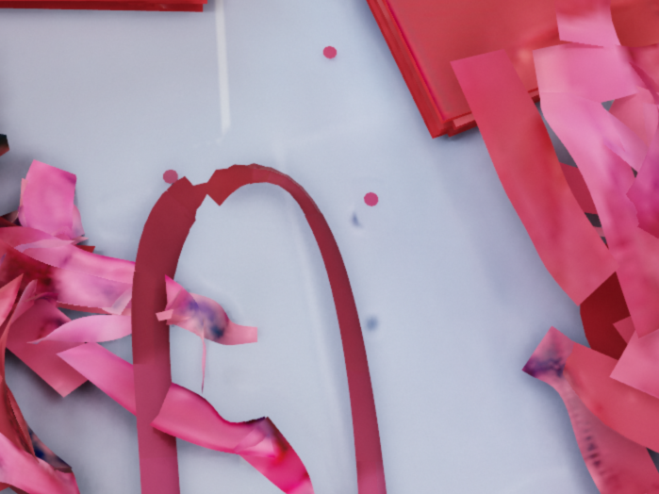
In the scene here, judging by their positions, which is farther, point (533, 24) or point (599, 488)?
point (533, 24)

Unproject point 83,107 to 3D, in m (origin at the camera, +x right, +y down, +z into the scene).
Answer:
(-0.095, -0.054, 0.318)

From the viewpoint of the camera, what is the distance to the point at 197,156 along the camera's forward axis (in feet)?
1.037

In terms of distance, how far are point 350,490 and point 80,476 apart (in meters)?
0.091

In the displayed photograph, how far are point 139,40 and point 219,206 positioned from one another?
77mm

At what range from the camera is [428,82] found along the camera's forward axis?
313 mm

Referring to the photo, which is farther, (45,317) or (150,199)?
(150,199)

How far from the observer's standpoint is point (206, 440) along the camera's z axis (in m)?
0.280

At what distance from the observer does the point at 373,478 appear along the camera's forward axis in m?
0.283

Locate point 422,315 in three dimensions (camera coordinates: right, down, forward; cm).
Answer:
(3.4, 2.5, 30.7)

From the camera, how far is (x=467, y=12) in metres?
0.324

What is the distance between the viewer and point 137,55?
32.6 centimetres

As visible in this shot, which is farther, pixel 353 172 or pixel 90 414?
pixel 353 172

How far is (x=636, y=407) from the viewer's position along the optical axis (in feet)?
0.909

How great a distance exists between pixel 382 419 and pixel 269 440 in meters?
0.041

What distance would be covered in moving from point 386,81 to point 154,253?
0.116 m

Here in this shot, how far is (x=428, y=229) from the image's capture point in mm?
317
